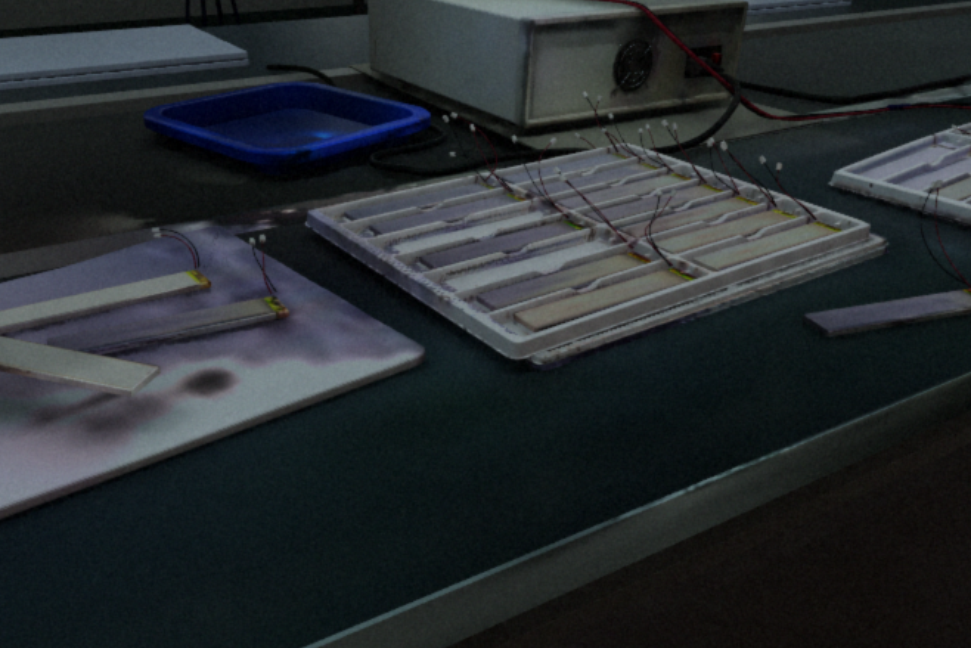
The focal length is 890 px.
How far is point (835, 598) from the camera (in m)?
1.401
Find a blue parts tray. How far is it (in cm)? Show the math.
Pixel: (313, 111)
Endpoints: (186, 146), (410, 104)
Size in pixels = √((410 - 186)² + (146 - 104)²) = 228 px
Physical size ≈ 23.3 cm
Depth = focal length × physical size / size in pixels = 890 × 23.3 / 228 = 91.0 cm
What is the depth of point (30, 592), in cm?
33.1
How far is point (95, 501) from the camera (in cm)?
37.9
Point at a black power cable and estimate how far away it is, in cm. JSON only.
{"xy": [440, 173], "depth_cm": 79.3}
